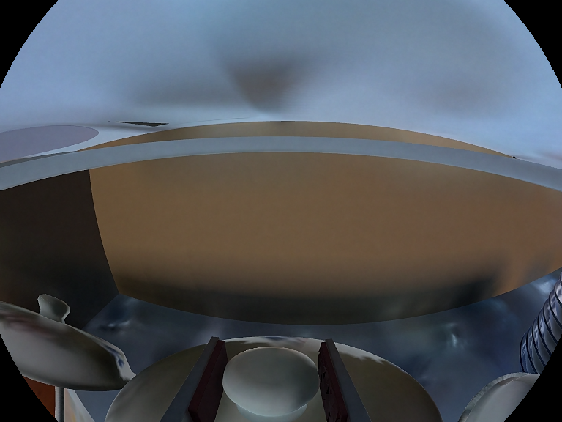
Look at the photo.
Input: Camera distance of the lid at pixel 110,362? Answer in inches. Format: JSON
Output: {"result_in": 4.1}
Input: What distance separates the surface at 293,377 from the camera? Answer in inches. Format: JSON
Output: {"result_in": 2.5}
Input: What's the z-distance of the surface at 257,365 from the camera? Answer in inches. Format: JSON
Output: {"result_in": 2.8}
Input: depth from camera for the surface at 312,345
Answer in inches. Format: JSON
Output: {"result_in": 5.3}
Input: what depth is the surface at 313,346 at
Answer in inches. Format: JSON
Output: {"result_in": 5.2}
Input: Guess how far the surface at 214,341 is from the lens. Answer in inches. Format: JSON
Output: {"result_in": 3.1}
